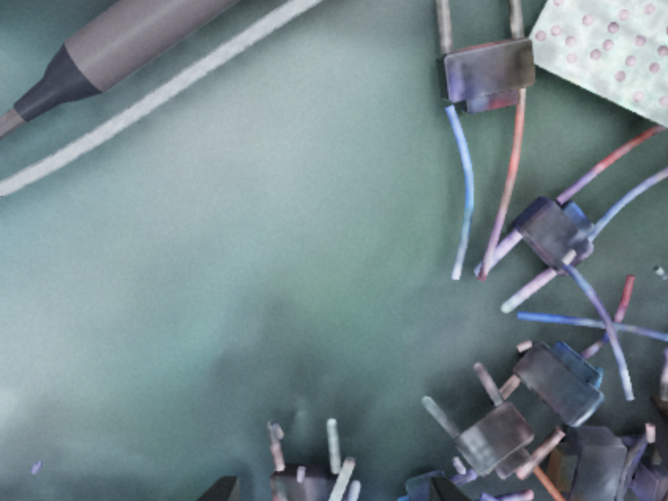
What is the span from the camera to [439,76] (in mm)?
174

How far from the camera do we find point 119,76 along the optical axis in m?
0.15

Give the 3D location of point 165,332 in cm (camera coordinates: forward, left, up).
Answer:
(19.2, 5.0, -2.4)

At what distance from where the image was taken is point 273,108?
17.5 cm

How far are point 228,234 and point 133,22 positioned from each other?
2.48 inches

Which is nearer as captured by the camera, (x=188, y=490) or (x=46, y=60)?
(x=46, y=60)

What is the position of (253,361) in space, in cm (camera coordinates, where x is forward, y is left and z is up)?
(19.8, 2.5, -3.4)

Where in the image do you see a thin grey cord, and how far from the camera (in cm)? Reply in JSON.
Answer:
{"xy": [109, 125], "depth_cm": 15.8}

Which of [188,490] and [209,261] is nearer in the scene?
[209,261]

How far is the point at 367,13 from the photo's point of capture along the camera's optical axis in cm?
17.0

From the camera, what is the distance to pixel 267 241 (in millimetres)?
186

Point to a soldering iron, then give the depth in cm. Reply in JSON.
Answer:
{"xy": [142, 24], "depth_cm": 14.7}

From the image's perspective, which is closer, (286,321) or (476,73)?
(476,73)

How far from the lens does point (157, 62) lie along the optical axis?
0.17 meters

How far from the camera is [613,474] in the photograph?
21.1cm

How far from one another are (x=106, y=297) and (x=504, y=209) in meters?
0.12

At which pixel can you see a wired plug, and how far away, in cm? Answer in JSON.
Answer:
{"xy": [534, 223], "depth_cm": 18.5}

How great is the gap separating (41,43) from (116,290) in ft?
0.23

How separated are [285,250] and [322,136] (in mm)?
35

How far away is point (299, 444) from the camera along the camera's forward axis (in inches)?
8.24
